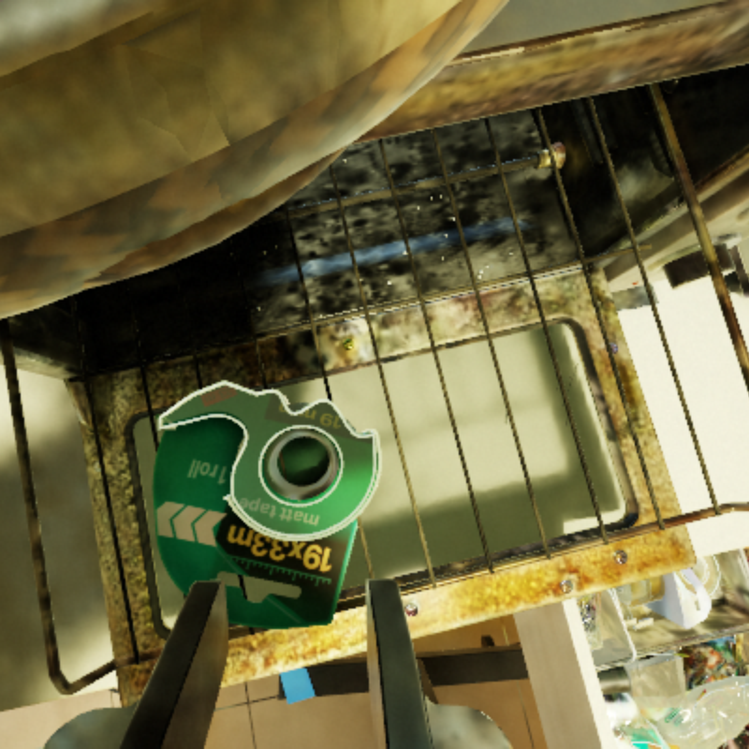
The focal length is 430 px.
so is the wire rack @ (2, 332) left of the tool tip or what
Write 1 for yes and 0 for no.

1

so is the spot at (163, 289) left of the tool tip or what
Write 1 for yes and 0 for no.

1

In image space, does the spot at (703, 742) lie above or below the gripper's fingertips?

below

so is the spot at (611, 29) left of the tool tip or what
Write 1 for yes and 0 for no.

0

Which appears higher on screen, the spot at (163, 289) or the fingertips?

the spot at (163, 289)

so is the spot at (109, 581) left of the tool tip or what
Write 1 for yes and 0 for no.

1

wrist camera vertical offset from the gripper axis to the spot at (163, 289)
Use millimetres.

up: 61 millimetres

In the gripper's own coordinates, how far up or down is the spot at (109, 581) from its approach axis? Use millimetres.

down: 103 millimetres

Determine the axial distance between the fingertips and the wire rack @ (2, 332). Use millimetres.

100 millimetres

